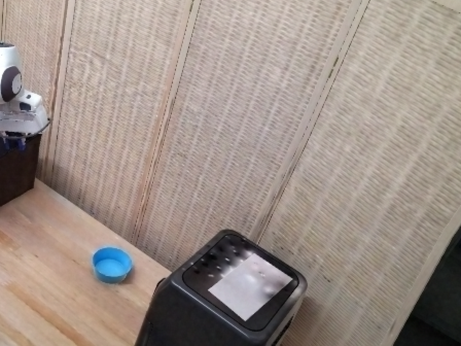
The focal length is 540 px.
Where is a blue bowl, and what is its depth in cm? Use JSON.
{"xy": [106, 262], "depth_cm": 165.8}
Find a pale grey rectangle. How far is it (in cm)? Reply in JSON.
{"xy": [261, 280], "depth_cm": 128.8}
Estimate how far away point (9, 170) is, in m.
1.696
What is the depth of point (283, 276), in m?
1.316
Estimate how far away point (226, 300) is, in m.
1.213
